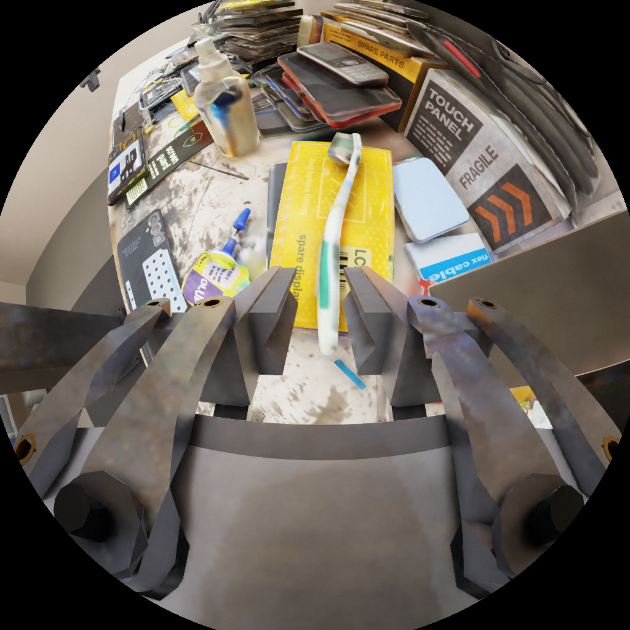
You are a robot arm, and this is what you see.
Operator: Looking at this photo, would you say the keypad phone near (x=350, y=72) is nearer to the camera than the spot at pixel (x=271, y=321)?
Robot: no
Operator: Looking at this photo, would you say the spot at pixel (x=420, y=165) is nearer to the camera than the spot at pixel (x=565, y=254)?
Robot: no
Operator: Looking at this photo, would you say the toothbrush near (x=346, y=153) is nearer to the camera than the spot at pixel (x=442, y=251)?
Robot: yes
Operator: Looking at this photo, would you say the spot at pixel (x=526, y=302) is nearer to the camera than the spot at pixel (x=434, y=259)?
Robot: yes
